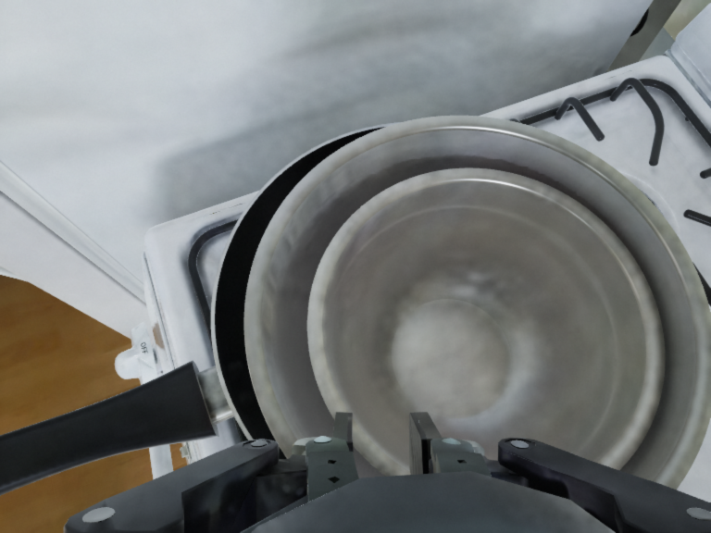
> What distance separates the stove grate near column 672, row 93 from the camera in centimetres?
45.8
> What's the z-distance of the knob near column 144, row 365 from the camera in centimetres?
40.4
> which one closer to camera, the spot at pixel column 705, row 359 or the spot at pixel column 679, row 54?
spot at pixel column 705, row 359
> Give an estimate of the distance between the knob near column 144, row 365 and the spot at pixel column 705, row 359. I need it in centimetres.
37.4
> Between the stove grate near column 672, row 93 and the spot at pixel column 264, row 139, what's the distance in centimetres?
38.0
> What depth would a depth sensor at the camera report for the spot at pixel column 507, row 64 in centimetres?
52.5
> Next: the spot at pixel column 264, row 139 or the spot at pixel column 394, row 464, which is closer to the camera?
spot at pixel column 394, row 464
